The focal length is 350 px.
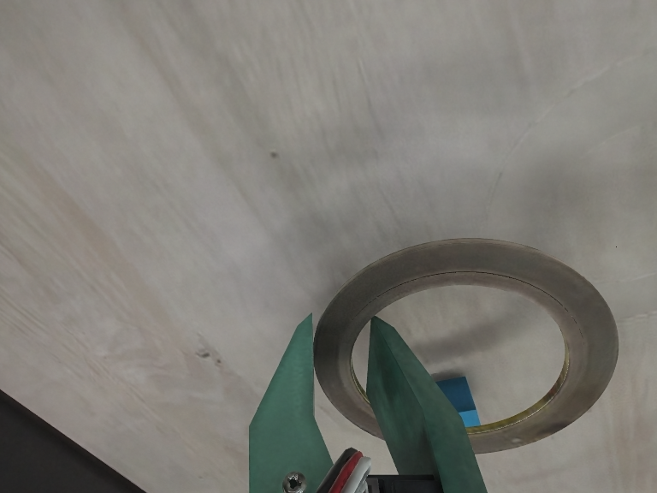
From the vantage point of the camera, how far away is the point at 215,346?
186mm

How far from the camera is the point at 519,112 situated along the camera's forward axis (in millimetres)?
121

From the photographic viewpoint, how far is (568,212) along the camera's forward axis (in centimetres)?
13.7

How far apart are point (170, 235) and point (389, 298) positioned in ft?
0.325

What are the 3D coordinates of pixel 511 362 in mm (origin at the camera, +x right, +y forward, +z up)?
(92, 178, -58)

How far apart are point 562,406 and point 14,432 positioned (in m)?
0.296

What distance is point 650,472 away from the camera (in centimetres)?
21.6

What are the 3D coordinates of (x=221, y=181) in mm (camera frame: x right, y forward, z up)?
(-42, 140, 26)

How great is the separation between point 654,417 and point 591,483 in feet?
0.223

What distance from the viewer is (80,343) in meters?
0.192

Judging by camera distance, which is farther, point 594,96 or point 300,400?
point 594,96

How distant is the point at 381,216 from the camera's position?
5.63 inches

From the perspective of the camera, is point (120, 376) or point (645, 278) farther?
point (120, 376)

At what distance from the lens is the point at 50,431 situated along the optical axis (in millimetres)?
232

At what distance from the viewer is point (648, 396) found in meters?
0.184

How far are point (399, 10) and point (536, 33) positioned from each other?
1.70 inches

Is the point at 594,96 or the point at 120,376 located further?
the point at 120,376
